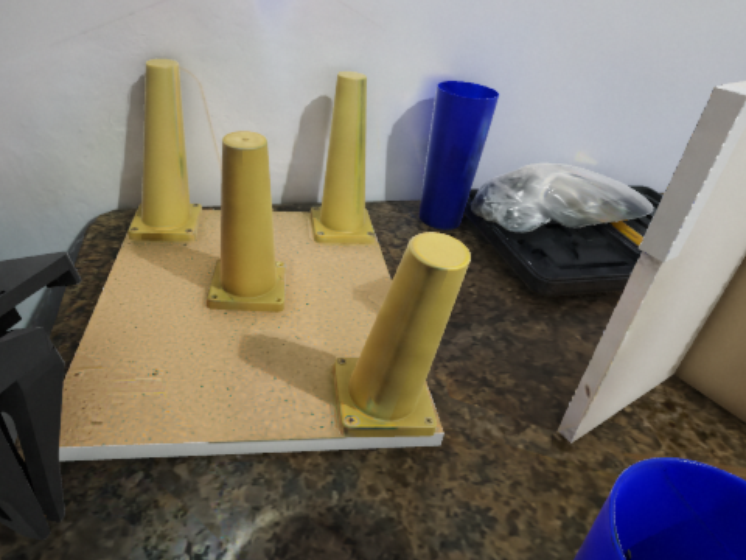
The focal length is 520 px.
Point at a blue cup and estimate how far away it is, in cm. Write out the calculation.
Location: (445, 164)
Opposite edges: (440, 230), (469, 82)
Apparent size = √((469 - 440)² + (230 - 82)²) = 151 px
Real size ≈ 16.4 cm
Depth = focal length · real size / apparent size = 520 · 16.4 / 151 = 56.5 cm
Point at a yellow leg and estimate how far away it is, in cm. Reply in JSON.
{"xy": [243, 195], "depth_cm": 34.7}
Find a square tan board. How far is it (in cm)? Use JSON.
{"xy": [331, 332], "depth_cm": 40.8}
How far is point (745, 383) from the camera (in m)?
0.38
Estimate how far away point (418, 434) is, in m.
0.33
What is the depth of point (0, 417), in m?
0.22
